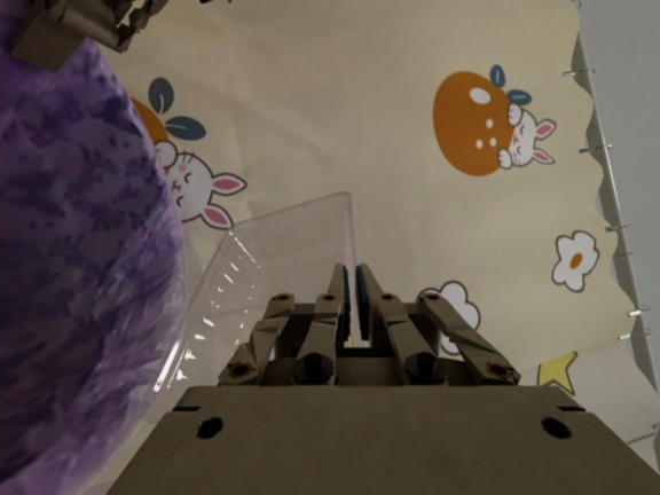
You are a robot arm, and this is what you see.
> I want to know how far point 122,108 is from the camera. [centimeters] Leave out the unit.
22.8
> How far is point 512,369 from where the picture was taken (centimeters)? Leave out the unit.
6.9
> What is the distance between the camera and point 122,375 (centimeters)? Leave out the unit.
18.9
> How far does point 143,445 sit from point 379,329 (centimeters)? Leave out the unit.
8.0
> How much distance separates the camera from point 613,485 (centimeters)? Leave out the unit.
3.8
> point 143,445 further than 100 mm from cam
No
